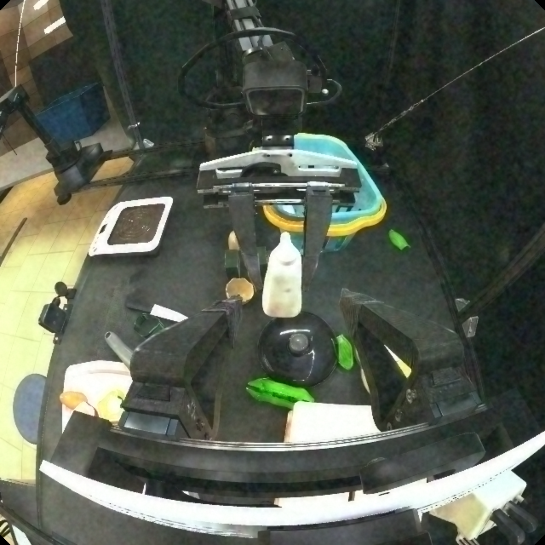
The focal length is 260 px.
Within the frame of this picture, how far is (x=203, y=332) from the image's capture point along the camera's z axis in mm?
90

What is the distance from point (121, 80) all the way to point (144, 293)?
61.1 cm

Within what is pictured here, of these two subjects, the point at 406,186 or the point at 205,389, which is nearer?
the point at 205,389

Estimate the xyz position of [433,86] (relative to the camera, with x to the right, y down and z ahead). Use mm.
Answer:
(340, -394, 378)

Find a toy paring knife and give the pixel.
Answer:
(155, 311)

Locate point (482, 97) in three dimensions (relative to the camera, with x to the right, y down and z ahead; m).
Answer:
(0.343, -0.286, 0.257)

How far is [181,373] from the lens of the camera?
6.9cm

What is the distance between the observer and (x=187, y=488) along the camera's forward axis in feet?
0.21

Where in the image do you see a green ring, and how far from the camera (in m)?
[152, 331], 0.365 m

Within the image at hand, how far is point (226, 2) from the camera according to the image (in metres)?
0.23

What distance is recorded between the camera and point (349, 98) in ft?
1.98

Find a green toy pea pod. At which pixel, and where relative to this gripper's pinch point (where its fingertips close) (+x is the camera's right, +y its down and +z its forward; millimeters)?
(262, 385), offset (-23, 133, 169)

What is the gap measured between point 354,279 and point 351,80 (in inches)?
21.83

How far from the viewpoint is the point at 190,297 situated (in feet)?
1.38

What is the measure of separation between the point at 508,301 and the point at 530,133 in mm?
244

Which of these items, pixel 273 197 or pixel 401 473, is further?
pixel 273 197

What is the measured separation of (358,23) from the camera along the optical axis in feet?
1.35

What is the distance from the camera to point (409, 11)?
13.45 inches

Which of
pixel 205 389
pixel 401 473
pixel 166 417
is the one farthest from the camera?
pixel 205 389

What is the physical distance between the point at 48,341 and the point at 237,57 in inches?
65.80
